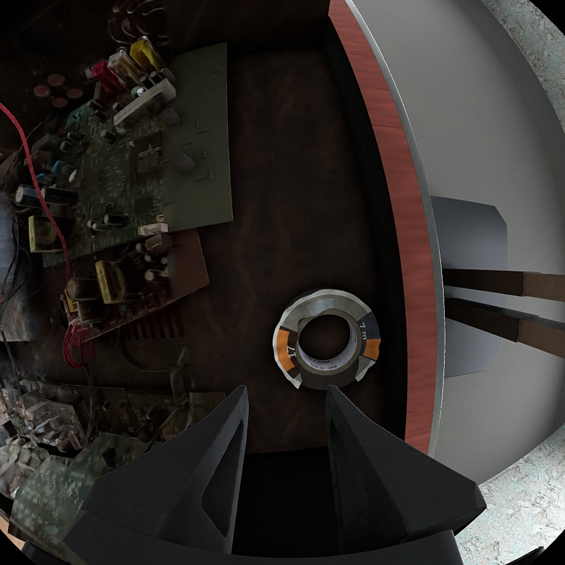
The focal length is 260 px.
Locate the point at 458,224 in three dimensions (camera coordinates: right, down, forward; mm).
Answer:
(573, -187, 691)

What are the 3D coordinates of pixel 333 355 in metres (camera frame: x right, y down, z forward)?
(0.033, 0.047, 0.161)

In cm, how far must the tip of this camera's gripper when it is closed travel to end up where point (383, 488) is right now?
7.0

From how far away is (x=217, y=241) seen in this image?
0.16 metres

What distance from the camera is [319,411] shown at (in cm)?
16.5

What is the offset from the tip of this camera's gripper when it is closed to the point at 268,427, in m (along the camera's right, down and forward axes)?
(-0.012, 0.055, 0.062)

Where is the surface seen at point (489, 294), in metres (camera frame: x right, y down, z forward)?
(0.721, 0.041, 0.701)

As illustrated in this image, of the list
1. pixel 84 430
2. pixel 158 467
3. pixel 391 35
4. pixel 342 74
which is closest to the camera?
pixel 158 467

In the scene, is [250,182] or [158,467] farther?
[250,182]

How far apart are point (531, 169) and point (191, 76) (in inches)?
68.18

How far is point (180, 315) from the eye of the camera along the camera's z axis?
162 millimetres

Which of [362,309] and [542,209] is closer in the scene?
[362,309]

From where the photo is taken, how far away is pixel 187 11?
0.09 meters

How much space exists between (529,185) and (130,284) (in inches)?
67.75

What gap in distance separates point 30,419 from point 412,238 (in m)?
0.34

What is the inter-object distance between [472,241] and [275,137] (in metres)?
0.84

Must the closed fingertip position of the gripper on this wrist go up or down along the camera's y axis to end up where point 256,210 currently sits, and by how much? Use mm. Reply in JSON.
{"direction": "up", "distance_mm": 94}

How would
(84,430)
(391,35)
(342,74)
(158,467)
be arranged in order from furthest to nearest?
(391,35) > (84,430) > (342,74) > (158,467)

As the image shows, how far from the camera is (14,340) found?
0.15 metres

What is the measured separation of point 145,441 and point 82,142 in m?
0.23

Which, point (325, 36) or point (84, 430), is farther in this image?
point (84, 430)

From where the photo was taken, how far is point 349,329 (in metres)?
0.16

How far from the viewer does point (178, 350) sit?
16.4 cm

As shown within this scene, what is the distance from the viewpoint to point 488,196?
2.964 ft

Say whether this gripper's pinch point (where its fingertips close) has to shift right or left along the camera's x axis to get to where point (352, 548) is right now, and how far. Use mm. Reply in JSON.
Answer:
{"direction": "right", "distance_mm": 19}

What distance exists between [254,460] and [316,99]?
270 mm

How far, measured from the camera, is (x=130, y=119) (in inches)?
4.99
